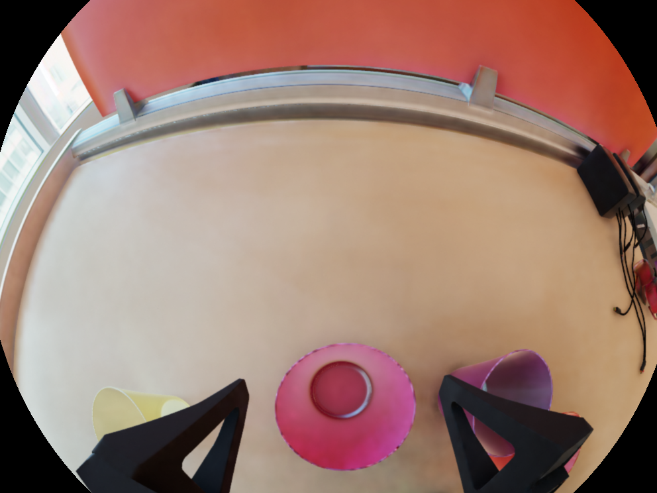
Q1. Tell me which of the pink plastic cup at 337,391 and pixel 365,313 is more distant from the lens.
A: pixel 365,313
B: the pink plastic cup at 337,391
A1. A

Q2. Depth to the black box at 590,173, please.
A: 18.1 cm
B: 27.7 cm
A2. B

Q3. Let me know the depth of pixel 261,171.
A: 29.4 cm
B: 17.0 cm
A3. A

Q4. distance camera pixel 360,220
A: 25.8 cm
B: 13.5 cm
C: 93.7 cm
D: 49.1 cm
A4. A

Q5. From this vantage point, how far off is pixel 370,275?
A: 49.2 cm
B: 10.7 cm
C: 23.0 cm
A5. C

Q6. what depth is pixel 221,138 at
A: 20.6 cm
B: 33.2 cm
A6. B

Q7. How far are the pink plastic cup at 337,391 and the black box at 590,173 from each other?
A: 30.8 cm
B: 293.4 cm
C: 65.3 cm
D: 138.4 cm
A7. C

